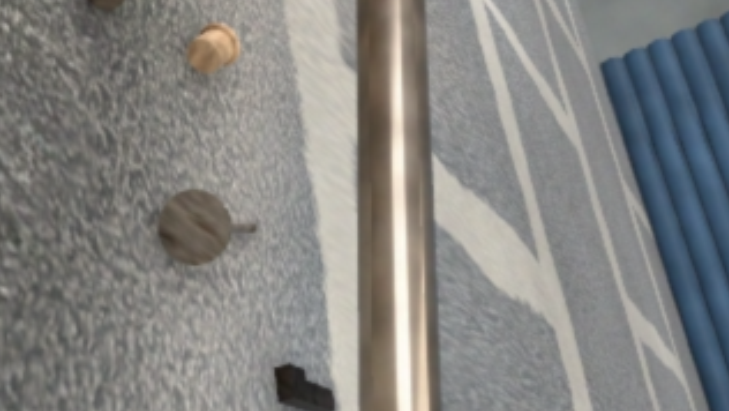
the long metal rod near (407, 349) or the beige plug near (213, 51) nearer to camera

the long metal rod

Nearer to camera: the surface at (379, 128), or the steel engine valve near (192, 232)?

the surface at (379, 128)

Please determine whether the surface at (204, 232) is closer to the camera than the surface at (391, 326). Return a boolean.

false

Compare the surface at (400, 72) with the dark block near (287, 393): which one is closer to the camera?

the surface at (400, 72)

